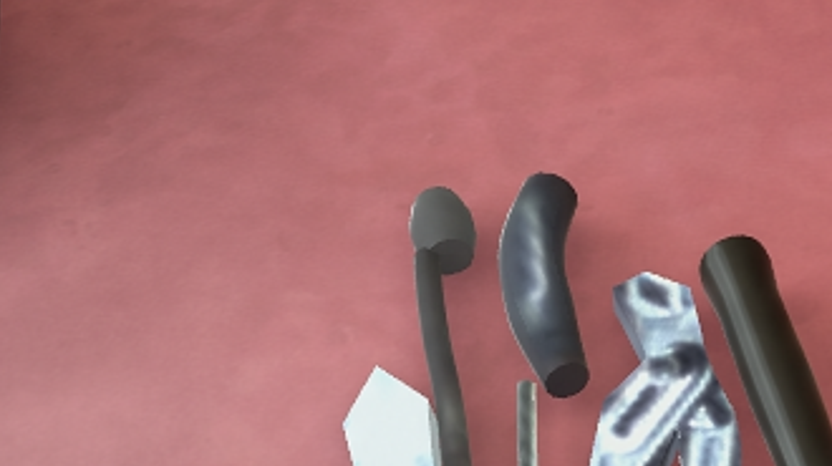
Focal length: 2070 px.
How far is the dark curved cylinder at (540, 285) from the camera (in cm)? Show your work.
Actual size: about 2.3 cm
Opposite edges: (502, 288), (567, 283)
Apparent size = sqrt((567 - 502)^2 + (288 - 283)^2) = 65 px
Depth = focal length * actual size / apparent size = 2070 * 2.3 / 65 = 73.2 cm
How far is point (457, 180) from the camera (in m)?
0.800
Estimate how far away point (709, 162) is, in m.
0.794
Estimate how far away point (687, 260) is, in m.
0.754
